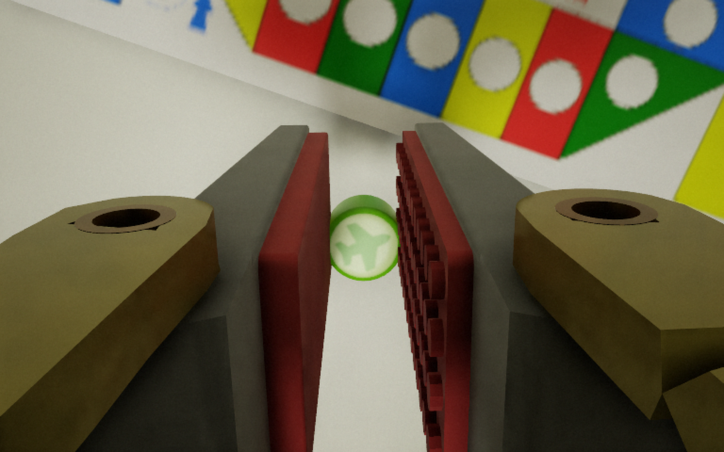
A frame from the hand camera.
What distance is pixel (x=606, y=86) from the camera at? It's roughly 13.6 centimeters from the lens.
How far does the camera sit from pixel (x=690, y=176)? About 14.1 centimeters from the camera.
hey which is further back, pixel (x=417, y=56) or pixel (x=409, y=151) Pixel (x=417, y=56) sits farther back.
